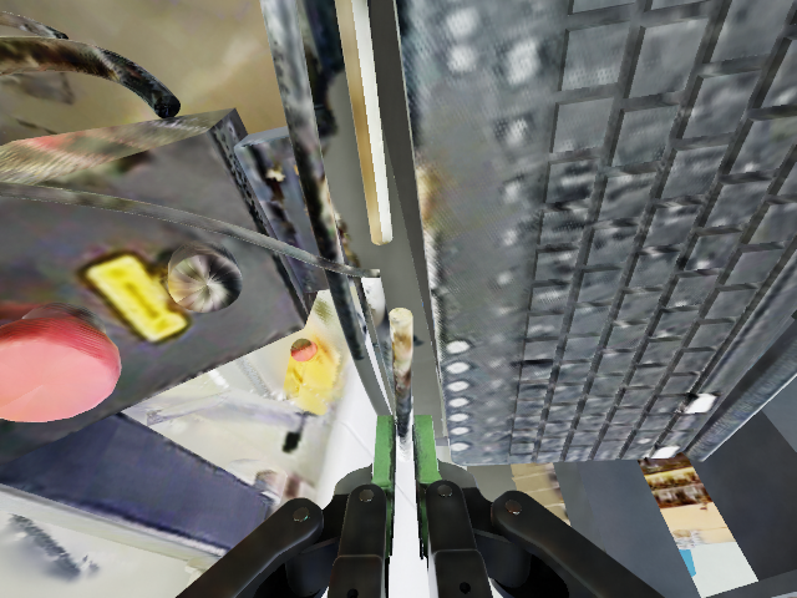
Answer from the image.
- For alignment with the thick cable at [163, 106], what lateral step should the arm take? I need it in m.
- 0.110 m left
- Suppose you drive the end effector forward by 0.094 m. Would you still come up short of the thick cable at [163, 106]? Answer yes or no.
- No
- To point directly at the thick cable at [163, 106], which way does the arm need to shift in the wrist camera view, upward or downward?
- Up
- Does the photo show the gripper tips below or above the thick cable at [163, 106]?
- Below
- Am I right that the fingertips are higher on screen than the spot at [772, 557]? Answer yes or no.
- Yes
